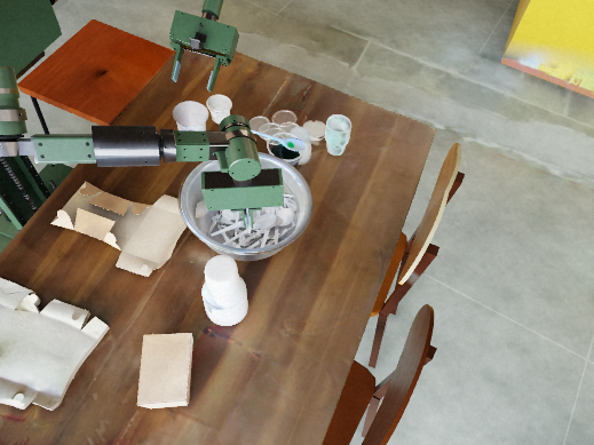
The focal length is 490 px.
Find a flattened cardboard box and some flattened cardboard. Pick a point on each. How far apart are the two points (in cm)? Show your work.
Flattened cardboard box: at (144, 239), depth ≈ 119.4 cm
Flattened cardboard: at (26, 363), depth ≈ 100.9 cm
Gap in the image plane ≈ 31.8 cm
Depth gap = 119.4 - 100.9 = 18.5 cm
Distance = sqrt(gap in the image plane^2 + depth gap^2) = sqrt(31.8^2 + 18.5^2) = 36.8 cm
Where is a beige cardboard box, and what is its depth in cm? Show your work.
Position in the image: (168, 387)
Opposite edges: (163, 407), (167, 334)
Size in pixels = sqrt((167 - 163)^2 + (407 - 334)^2) = 73 px
Actual size ≈ 15.1 cm
Depth = focal length * actual size / size in pixels = 490 * 15.1 / 73 = 101.4 cm
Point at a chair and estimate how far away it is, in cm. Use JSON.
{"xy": [387, 418], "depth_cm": 99.4}
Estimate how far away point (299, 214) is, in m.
1.221
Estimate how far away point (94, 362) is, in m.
1.045
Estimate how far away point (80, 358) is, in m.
1.029
